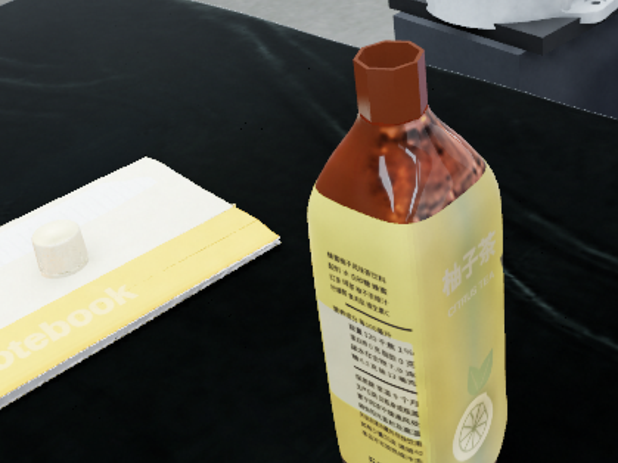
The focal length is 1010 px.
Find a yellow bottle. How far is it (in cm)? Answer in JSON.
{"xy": [410, 202], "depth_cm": 34.9}
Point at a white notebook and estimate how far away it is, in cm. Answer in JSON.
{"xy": [5, 313], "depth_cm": 58.8}
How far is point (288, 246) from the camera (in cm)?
61.5
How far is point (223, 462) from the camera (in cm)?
47.5
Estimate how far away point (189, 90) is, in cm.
82.0
